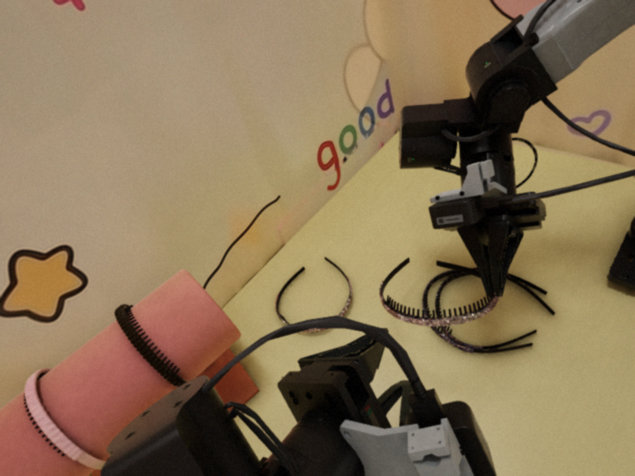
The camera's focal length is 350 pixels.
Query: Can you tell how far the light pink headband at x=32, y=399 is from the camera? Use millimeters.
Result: Approximately 353 mm.
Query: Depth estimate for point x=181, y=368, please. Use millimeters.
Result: 405 mm, roughly.
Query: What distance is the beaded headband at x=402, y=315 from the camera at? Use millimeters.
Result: About 390 mm from the camera.
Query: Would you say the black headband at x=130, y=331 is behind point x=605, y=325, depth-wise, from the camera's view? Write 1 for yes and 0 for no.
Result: 0
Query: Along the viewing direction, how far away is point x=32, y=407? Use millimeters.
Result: It's 348 mm away.
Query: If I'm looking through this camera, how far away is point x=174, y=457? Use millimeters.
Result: About 153 mm from the camera.
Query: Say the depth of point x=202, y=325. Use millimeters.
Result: Looks like 411 mm.
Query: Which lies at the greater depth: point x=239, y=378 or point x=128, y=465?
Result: Probably point x=239, y=378.
